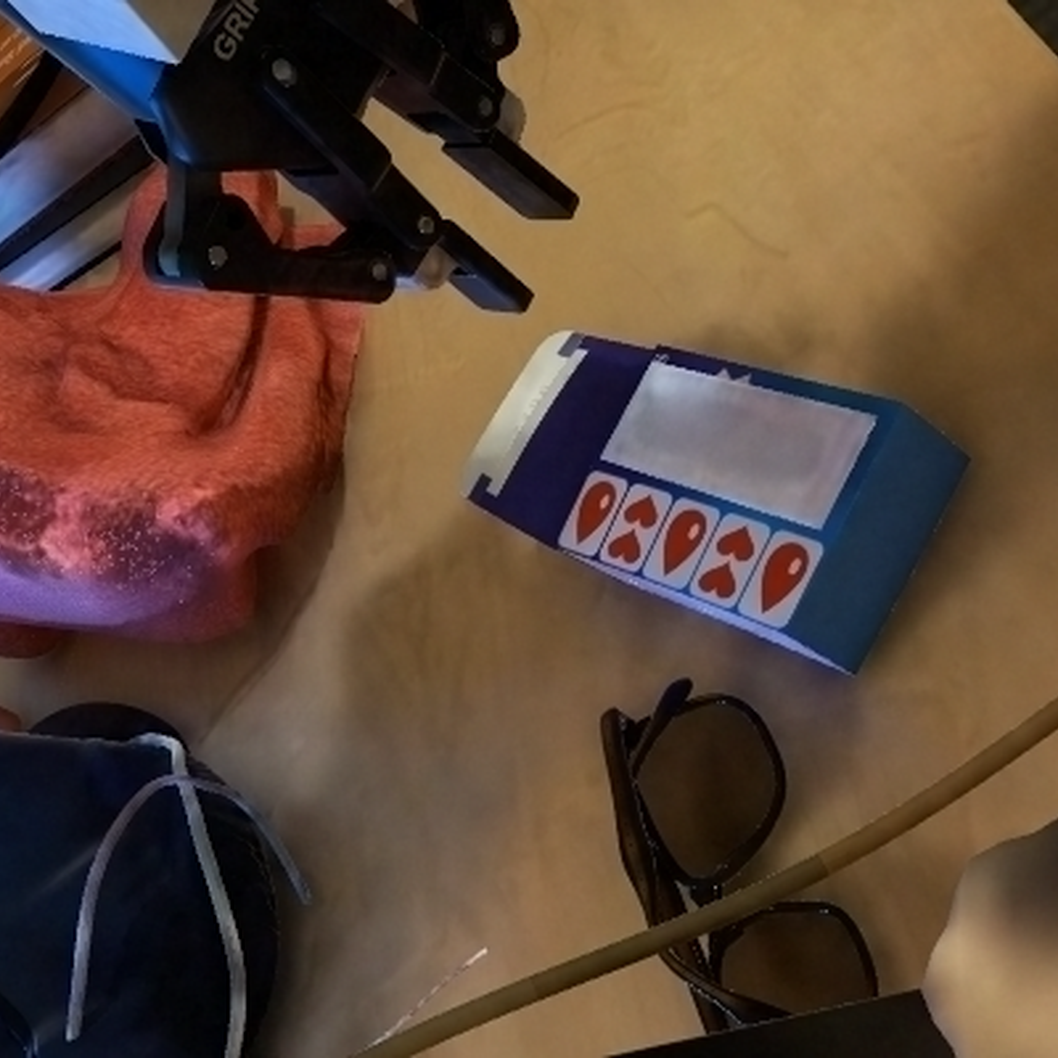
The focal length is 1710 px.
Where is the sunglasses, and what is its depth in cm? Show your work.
Pixel: (704, 829)
Endpoints: (656, 703), (731, 880)
Size in the image = sqrt((731 - 656)^2 + (880 - 703)^2) = 192 px
Physical size: about 5.7 cm
Distance from the camera = focal length * physical size / size in the image = 1710 * 5.7 / 192 = 50.8 cm
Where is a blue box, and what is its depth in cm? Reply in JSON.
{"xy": [800, 469], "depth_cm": 47.5}
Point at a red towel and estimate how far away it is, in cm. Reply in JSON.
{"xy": [75, 453], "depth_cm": 63.1}
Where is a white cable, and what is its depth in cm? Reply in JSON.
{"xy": [204, 863], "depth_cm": 56.5}
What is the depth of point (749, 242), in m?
0.599
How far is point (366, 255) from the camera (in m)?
0.437
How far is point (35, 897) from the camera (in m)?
0.602
